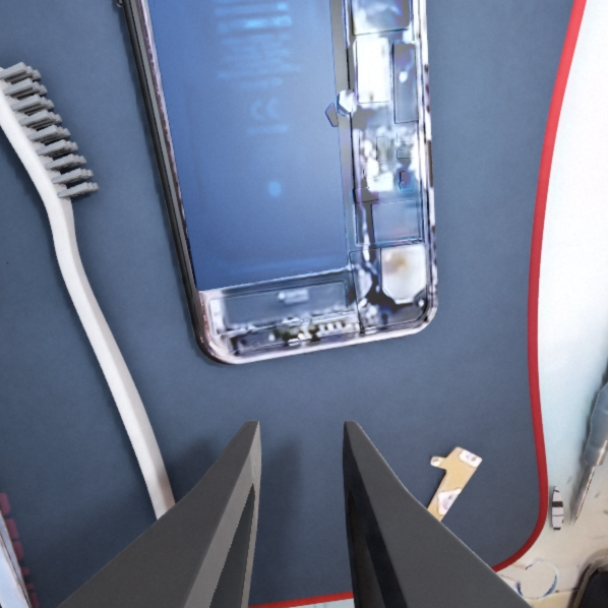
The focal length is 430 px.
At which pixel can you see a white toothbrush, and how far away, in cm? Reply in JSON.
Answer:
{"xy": [18, 93], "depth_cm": 10.8}

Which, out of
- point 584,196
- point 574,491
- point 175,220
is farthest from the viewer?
point 574,491

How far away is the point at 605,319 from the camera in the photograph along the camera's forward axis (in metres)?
0.156

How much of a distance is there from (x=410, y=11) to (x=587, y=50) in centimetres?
6.0

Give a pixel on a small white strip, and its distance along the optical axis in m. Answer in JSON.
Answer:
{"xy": [555, 523], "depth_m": 0.177}

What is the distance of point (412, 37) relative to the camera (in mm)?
118

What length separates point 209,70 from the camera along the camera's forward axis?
0.113 meters

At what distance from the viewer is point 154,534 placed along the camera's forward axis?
0.204ft

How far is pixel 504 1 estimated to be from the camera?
121 millimetres

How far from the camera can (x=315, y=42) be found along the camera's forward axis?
0.373 ft

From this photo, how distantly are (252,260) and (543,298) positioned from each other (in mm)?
104

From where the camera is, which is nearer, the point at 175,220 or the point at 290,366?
the point at 175,220

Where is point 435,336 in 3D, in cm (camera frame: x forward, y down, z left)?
(14.6, 1.1, -4.5)

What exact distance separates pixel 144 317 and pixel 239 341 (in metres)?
0.030

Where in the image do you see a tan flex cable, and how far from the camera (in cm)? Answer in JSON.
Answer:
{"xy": [458, 466], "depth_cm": 16.0}

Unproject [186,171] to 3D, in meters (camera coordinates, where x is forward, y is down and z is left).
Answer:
(0.119, -0.037, 0.033)

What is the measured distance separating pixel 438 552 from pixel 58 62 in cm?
14.0

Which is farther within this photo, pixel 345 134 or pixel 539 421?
pixel 539 421

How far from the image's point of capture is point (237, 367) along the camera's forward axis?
14.1 centimetres

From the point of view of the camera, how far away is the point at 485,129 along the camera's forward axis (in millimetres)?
130
